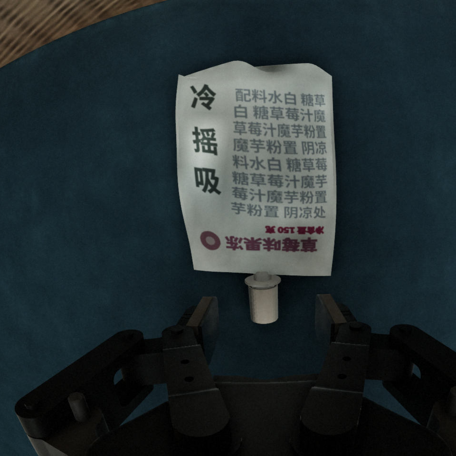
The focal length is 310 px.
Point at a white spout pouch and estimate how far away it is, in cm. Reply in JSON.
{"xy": [252, 125], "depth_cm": 14.4}
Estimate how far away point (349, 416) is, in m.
0.05
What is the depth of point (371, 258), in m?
0.18
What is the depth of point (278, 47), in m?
0.16
